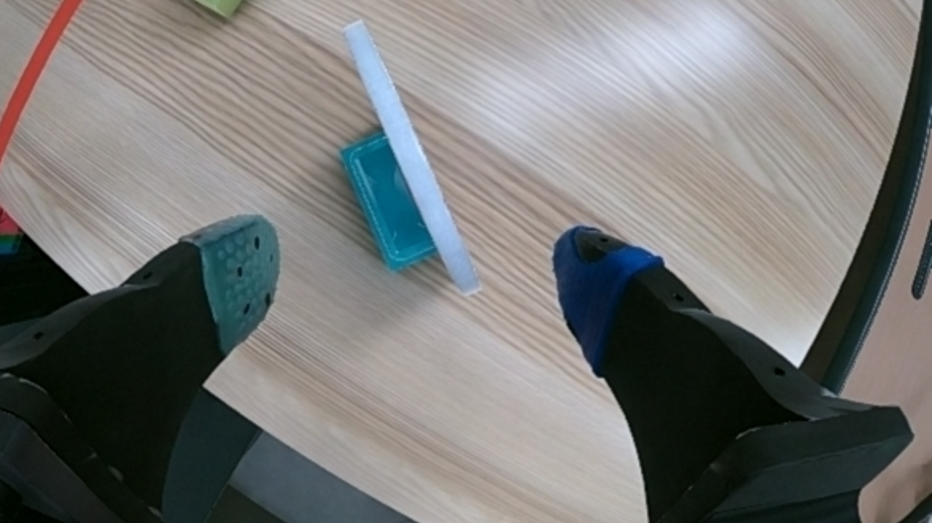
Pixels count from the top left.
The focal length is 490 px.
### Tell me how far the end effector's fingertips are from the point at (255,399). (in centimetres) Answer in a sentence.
The straight-line distance between the gripper tips and the point at (255,399) is 18.9 centimetres.

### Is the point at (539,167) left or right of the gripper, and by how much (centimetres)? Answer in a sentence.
Seen from the wrist camera, the point at (539,167) is offset from the fingertips by 5.5 centimetres right.

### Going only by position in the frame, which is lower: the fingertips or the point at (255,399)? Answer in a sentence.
In the frame, the point at (255,399) appears lower than the fingertips.

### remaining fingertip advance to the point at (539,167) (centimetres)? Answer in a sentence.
Moving straight along its axis, the tool tip reaches the level of the point at (539,167) after 12.4 centimetres.

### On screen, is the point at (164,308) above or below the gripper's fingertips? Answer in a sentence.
In the camera image, the point at (164,308) is below the gripper's fingertips.

